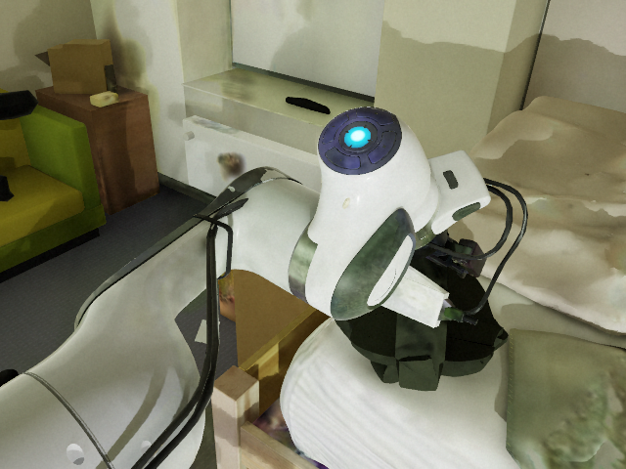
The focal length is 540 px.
Operator: Camera-to-point at (x=595, y=325) range, in mm?
Robot: 864 mm
Operator: How long would a straight line from the point at (x=595, y=325) to the point at (x=203, y=381) be, in mm?
Robot: 760 mm
Operator: Tell me the distance from the camera to the point at (x=597, y=68). Use mm.
Robot: 2263 mm
Operator: which one closer to camera, the point at (x=218, y=430) or the point at (x=392, y=254)?
Robot: The point at (x=392, y=254)
Operator: Is the point at (x=203, y=381) at a shallower depth than the point at (x=253, y=385)?
Robot: Yes
Operator: The point at (x=247, y=385) from the point at (x=253, y=385), distance, in mm?
Robot: 10 mm
Operator: How far is the point at (x=218, y=430) to the point at (x=597, y=68), in mm?
Robot: 2144 mm
